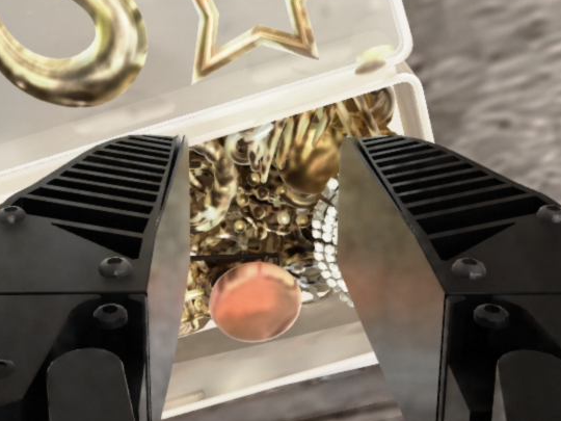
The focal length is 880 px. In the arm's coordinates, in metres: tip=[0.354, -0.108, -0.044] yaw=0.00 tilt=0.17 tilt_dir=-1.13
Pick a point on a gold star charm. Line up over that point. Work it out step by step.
Gold star charm: at (296, 5)
Going straight down, the gripper lands at: (236, 82)
Offset right in the picture ≈ 0.010 m
Offset up in the picture ≈ 0.025 m
Picture right, in the arm's axes = (cos(yaw), sin(yaw)) = (cos(0.00), sin(0.00)) = (1.000, 0.000)
Picture up, in the arm's axes = (-sin(yaw), cos(yaw)) = (0.000, 1.000)
Move = offset right × picture right + offset up × picture up = 0.010 × (1.000, 0.000) + 0.025 × (0.000, 1.000) = (0.010, 0.025) m
Target = tip + move = (0.354, -0.108) + (0.010, 0.025) = (0.364, -0.083) m
Length of the move = √(0.010² + 0.025²) = 0.027 m
Already lined up (within 0.02 m)? 0.027 ≥ 0.02, so no
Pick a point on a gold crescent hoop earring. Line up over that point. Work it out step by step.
Gold crescent hoop earring: at (74, 84)
Going straight down, the gripper lands at: (236, 82)
Offset right in the picture ≈ -0.035 m
Offset up in the picture ≈ 0.010 m
Picture right, in the arm's axes = (cos(yaw), sin(yaw)) = (cos(0.00), sin(0.00)) = (1.000, 0.000)
Picture up, in the arm's axes = (-sin(yaw), cos(yaw)) = (0.000, 1.000)
Move = offset right × picture right + offset up × picture up = -0.035 × (1.000, 0.000) + 0.010 × (0.000, 1.000) = (-0.035, 0.010) m
Target = tip + move = (0.354, -0.108) + (-0.035, 0.010) = (0.319, -0.098) m
Length of the move = √((-0.035)² + 0.010²) = 0.036 m
Already lined up (within 0.02 m)? 0.036 ≥ 0.02, so no
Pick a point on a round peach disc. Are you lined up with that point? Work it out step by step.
Round peach disc: at (258, 288)
Going straight down, the gripper lands at: (236, 82)
Offset right in the picture ≈ 0.004 m
Offset up in the picture ≈ -0.048 m
Picture right, in the arm's axes = (cos(yaw), sin(yaw)) = (cos(0.00), sin(0.00)) = (1.000, 0.000)
Picture up, in the arm's axes = (-sin(yaw), cos(yaw)) = (0.000, 1.000)
Move = offset right × picture right + offset up × picture up = 0.004 × (1.000, 0.000) + (-0.048) × (0.000, 1.000) = (0.004, -0.048) m
Target = tip + move = (0.354, -0.108) + (0.004, -0.048) = (0.358, -0.156) m
Length of the move = √(0.004² + (-0.048)²) = 0.048 m
Lined up (within 0.02 m)? 0.048 ≥ 0.02, so no
